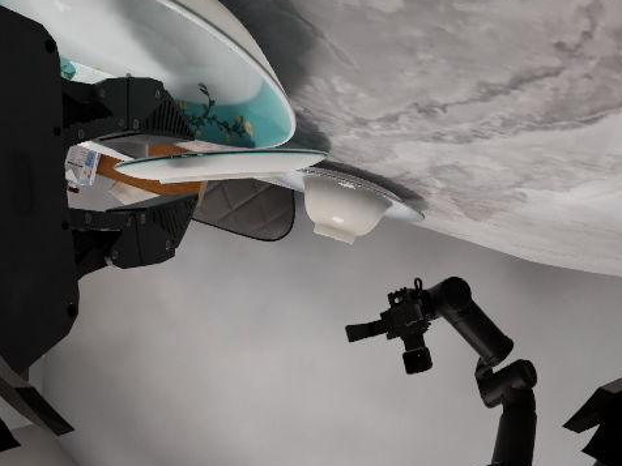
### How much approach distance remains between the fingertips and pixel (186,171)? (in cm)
1.4 cm from the fingertips.

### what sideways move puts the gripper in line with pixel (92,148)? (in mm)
It comes to 178 mm to the left.

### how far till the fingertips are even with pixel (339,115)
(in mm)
Something like 11 mm.

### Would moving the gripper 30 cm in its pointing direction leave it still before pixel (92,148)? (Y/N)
N.

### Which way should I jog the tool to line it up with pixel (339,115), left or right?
Easy: right.

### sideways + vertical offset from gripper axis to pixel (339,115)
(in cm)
Move 10.2 cm to the right and 3.2 cm up.

